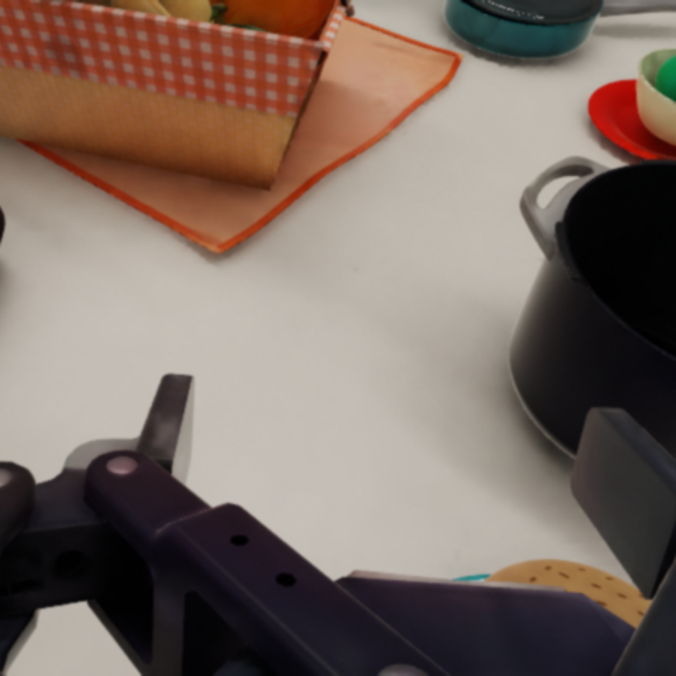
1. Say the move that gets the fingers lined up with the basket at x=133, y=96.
left: 99 millimeters, up: 60 millimeters
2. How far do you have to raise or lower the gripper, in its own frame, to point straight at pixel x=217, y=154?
up: 30 millimeters
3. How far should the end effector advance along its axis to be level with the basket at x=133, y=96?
242 millimeters
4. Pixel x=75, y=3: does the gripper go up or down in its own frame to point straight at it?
up
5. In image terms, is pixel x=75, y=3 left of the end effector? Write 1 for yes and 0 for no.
1
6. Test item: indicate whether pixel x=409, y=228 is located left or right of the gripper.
right
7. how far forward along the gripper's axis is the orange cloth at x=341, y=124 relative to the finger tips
328 millimeters
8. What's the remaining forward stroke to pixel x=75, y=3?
217 millimeters
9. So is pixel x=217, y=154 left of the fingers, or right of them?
left
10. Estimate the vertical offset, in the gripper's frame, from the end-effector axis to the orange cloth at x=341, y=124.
up: 40 millimeters
